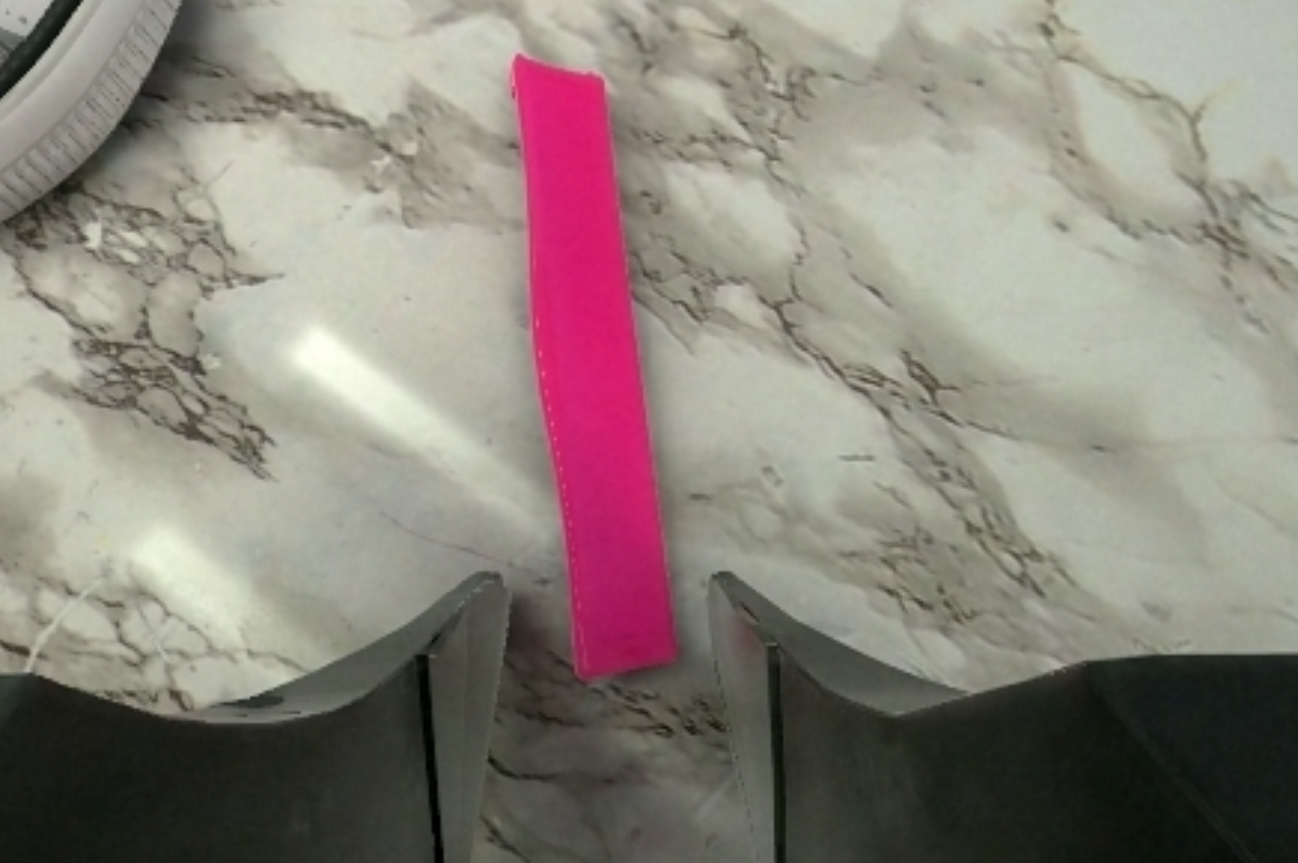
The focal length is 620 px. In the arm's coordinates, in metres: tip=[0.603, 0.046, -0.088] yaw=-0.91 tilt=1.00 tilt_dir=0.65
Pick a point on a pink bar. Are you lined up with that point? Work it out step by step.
Pink bar: at (561, 251)
Spot straight below the gripper: (600, 574)
Offset right in the image ≈ -0.008 m
Offset up in the image ≈ 0.082 m
Image right, in the arm's axes = (cos(yaw), sin(yaw)) = (cos(-0.91), sin(-0.91)) = (0.614, -0.790)
Image up, in the arm's axes = (-sin(yaw), cos(yaw)) = (0.790, 0.614)
Move = offset right · image right + offset up · image up = -0.008 · (0.614, -0.790) + 0.082 · (0.790, 0.614) = (0.060, 0.057) m
New position = tip + move = (0.603, 0.046) + (0.060, 0.057) = (0.663, 0.103) m
Length of the move = √(0.060² + 0.057²) = 0.083 m
Lined up (within 0.02 m)? 0.083 ≥ 0.02, so no
